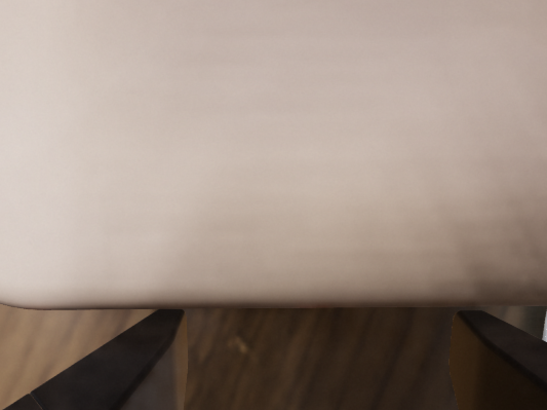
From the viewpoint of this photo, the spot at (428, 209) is 3.0 inches away.
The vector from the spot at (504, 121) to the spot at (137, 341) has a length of 2.0 inches.
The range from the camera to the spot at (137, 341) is 3.6 inches.
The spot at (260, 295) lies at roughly 3.0 inches from the camera.
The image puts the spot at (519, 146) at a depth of 3.0 inches.
